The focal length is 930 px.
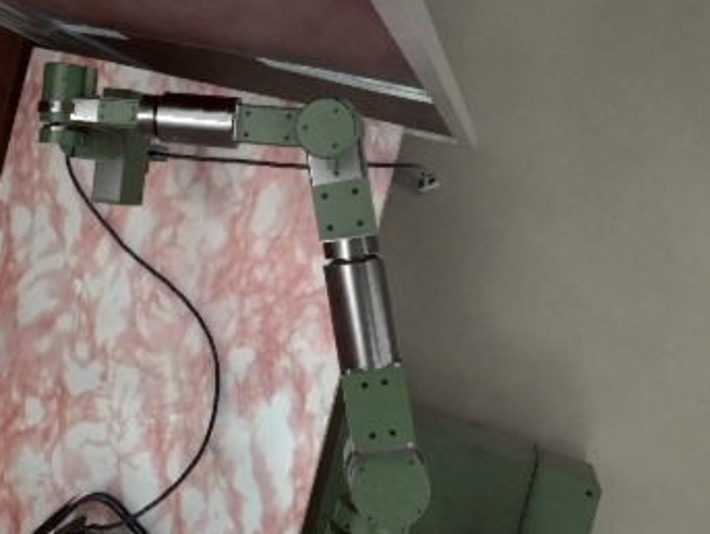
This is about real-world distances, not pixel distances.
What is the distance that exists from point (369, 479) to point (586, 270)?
3.960 ft

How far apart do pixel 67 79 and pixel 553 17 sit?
1.35m

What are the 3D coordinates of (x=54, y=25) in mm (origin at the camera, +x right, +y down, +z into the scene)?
(-523, -422, 1566)

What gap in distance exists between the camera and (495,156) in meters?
2.13

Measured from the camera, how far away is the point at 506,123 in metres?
2.13

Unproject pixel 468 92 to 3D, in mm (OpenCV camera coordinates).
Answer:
(253, -397, 2143)

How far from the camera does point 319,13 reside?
106.5cm

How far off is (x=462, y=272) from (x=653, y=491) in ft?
1.97

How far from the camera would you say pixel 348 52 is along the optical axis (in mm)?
1290

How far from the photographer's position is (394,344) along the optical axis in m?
1.01

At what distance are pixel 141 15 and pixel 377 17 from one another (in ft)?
1.60

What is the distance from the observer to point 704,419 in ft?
6.80

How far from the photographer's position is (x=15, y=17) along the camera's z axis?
146.4 centimetres

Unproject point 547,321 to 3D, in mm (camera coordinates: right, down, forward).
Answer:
(414, 117, 2123)

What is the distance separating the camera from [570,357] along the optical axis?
211.6 centimetres

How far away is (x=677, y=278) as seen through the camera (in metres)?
2.08
